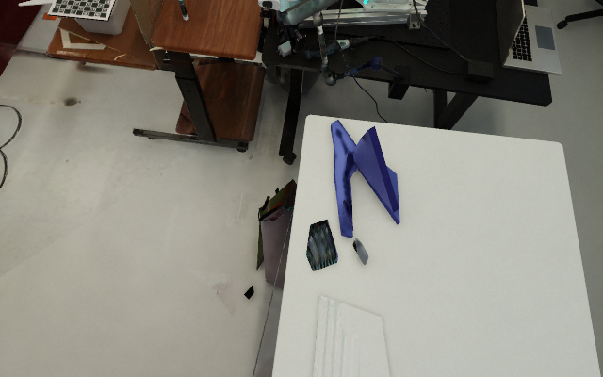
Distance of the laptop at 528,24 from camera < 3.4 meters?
yes
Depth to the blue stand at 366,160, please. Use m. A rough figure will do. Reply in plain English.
Seen from the camera, the blue stand at 366,160 lies at a depth of 0.9 meters.
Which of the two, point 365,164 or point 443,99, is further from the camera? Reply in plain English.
In terms of distance to the camera, between point 365,164 and point 443,99 the larger belongs to point 443,99.
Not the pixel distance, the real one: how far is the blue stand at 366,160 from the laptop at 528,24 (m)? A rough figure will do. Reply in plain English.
The 3D distance between the blue stand at 366,160 and the laptop at 528,24 comes to 1.0 meters.
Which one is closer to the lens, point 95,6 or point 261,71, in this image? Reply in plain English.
Between point 95,6 and point 261,71, the one closer to the camera is point 95,6.
